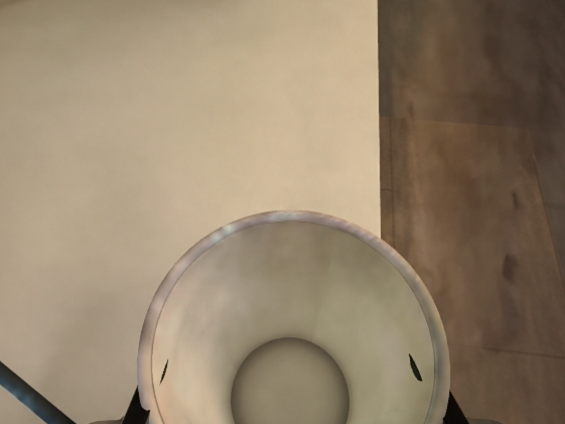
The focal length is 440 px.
Tell me how far it is between the spot at x=477, y=155 and the spot at x=446, y=26. In m, please. Digits only.
0.66
Guess how far the spot at x=446, y=26 is from the lens. In m, please. Digits only.
1.80
From the camera, how far is the spot at x=197, y=227, in m? Digits only.
0.33
Check if the spot at x=518, y=85 is closer to camera than the spot at x=81, y=191. Write 1 for yes and 0 for no.
0
Is the distance from the camera to the spot at x=510, y=93 smaller than the distance from the camera to the spot at x=132, y=38? Write 1 for yes and 0 for no.
0
Camera distance of the spot at x=477, y=155, in m? Digits only.
1.47
